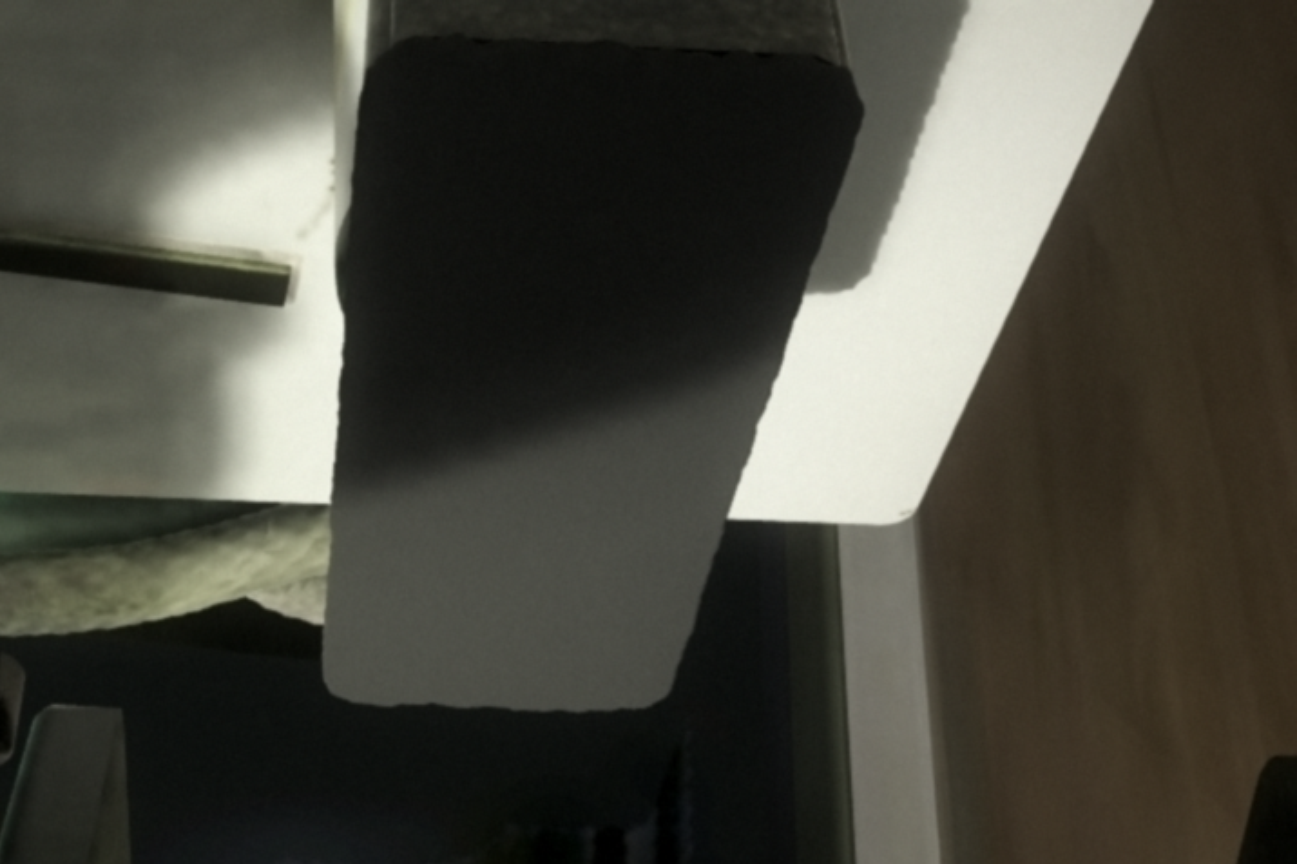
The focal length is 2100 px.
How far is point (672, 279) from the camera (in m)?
0.237
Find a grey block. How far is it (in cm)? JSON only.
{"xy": [560, 185], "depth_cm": 22.5}
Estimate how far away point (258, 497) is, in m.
0.443
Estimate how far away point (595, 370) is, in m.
0.251
